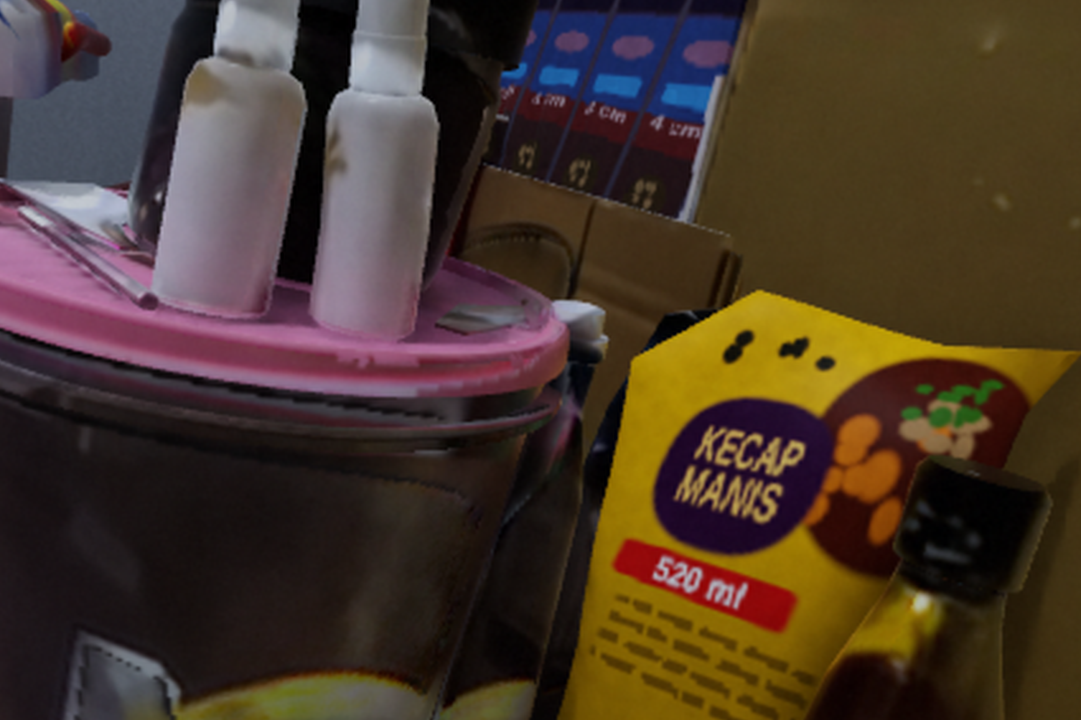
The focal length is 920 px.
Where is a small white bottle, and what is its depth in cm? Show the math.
Pixel: (372, 220)
Edges: (362, 338), (391, 35)
Apparent size = sqrt((391 - 362)^2 + (338 - 35)^2) = 304 px
Real size: about 8.2 cm
Distance = focal length * real size / apparent size = 920 * 8.2 / 304 = 24.8 cm
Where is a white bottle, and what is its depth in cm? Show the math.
Pixel: (260, 1)
Edges: (183, 102), (304, 124)
Apparent size = sqrt((304 - 183)^2 + (124 - 102)^2) = 123 px
Real size: about 3.1 cm
Distance = focal length * real size / apparent size = 920 * 3.1 / 123 = 23.2 cm
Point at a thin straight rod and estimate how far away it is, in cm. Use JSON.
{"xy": [64, 240], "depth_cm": 28.2}
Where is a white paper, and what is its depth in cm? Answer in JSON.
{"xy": [90, 217], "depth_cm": 32.5}
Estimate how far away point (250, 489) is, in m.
0.237
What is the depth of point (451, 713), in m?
0.330
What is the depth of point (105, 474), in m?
0.234
